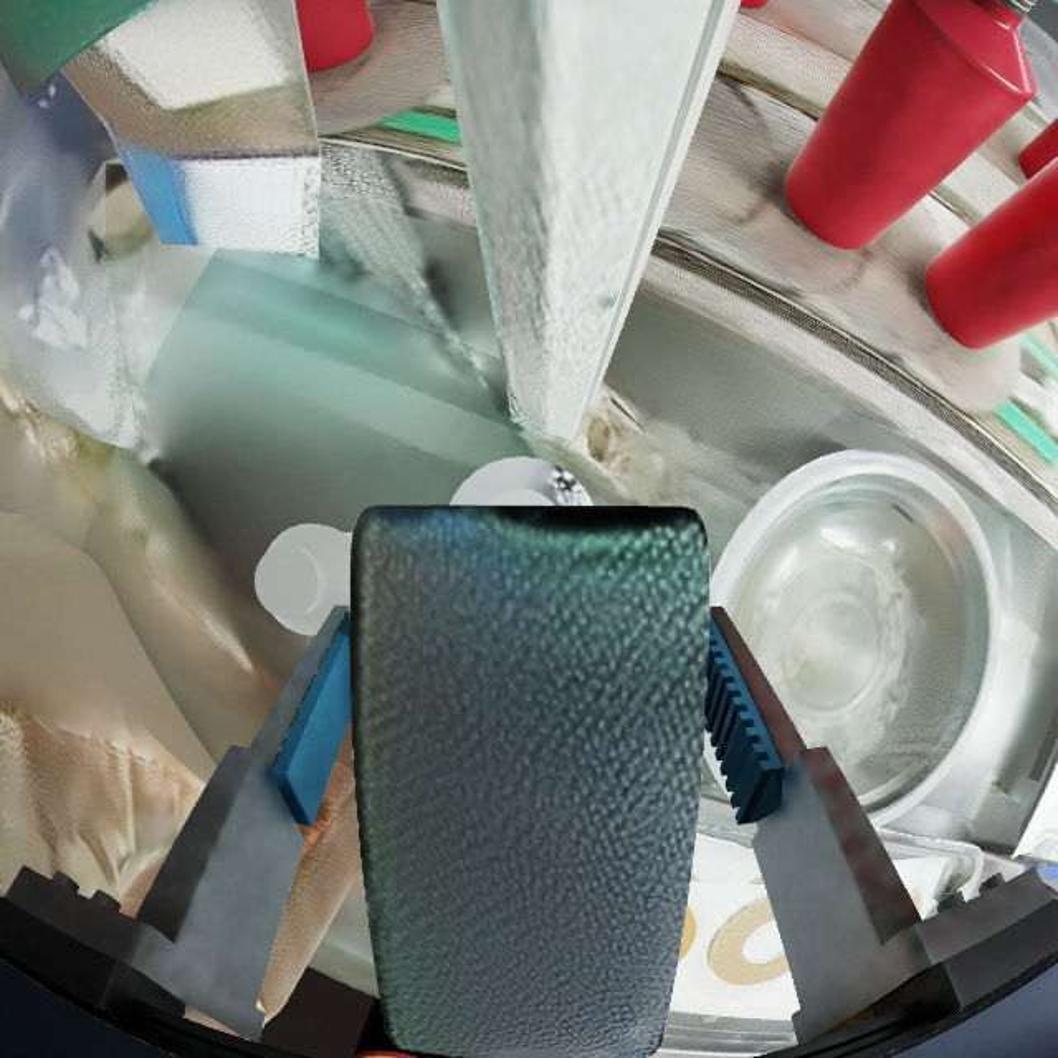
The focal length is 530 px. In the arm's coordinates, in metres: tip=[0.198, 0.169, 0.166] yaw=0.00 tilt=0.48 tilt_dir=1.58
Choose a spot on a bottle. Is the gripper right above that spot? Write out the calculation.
Bottle: at (876, 144)
Where the gripper would land: (529, 611)
Gap right in the image ≈ 0.171 m
Gap up in the image ≈ 0.218 m
Image right, in the arm's axes = (cos(yaw), sin(yaw)) = (cos(0.00), sin(0.00)) = (1.000, 0.000)
Image up, in the arm's axes = (-sin(yaw), cos(yaw)) = (0.000, 1.000)
Move = gap right · image right + gap up · image up = 0.171 · (1.000, 0.000) + 0.218 · (0.000, 1.000) = (0.171, 0.218) m
Target = tip + move = (0.198, 0.169) + (0.171, 0.218) = (0.369, 0.387) m
Distance to move = √(0.171² + 0.218²) = 0.277 m
Lined up (within 0.02 m)? 0.277 ≥ 0.02, so no
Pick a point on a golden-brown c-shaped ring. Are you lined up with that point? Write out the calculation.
Golden-brown c-shaped ring: at (729, 969)
Where the gripper would land: (529, 611)
Gap right in the image ≈ 0.133 m
Gap up in the image ≈ -0.259 m
Image right, in the arm's axes = (cos(yaw), sin(yaw)) = (cos(0.00), sin(0.00)) = (1.000, 0.000)
Image up, in the arm's axes = (-sin(yaw), cos(yaw)) = (0.000, 1.000)
Move = gap right · image right + gap up · image up = 0.133 · (1.000, 0.000) + (-0.259) · (0.000, 1.000) = (0.133, -0.259) m
Target = tip + move = (0.198, 0.169) + (0.133, -0.259) = (0.331, -0.090) m
Distance to move = √(0.133² + (-0.259)²) = 0.291 m
Lined up (within 0.02 m)? 0.291 ≥ 0.02, so no
